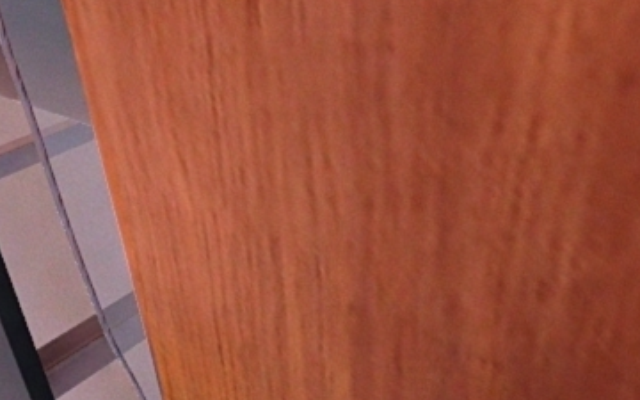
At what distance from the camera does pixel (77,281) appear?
approximately 1996 millimetres
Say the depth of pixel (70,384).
approximately 443 millimetres
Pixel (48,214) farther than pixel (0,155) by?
approximately 1196 millimetres
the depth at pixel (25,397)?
approximately 305 millimetres
